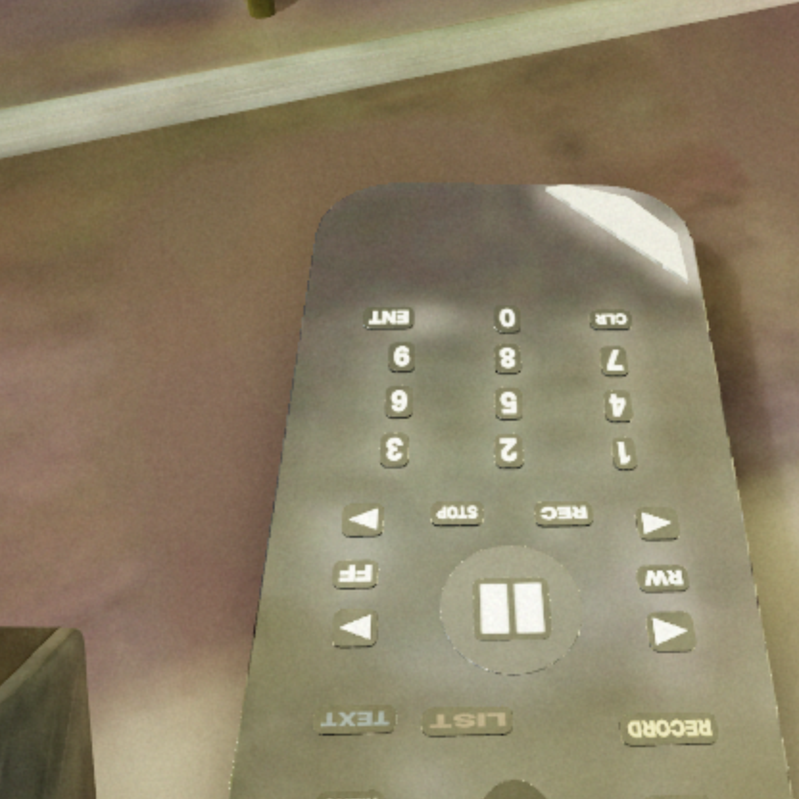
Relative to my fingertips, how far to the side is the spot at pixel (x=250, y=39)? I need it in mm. 54 millimeters left, roughly.
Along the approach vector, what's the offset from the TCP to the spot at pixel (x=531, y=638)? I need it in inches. About 0.5 inches, forward only.
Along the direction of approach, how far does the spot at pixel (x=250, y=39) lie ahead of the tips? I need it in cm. Roughly 13.5 centimeters ahead of the tips.
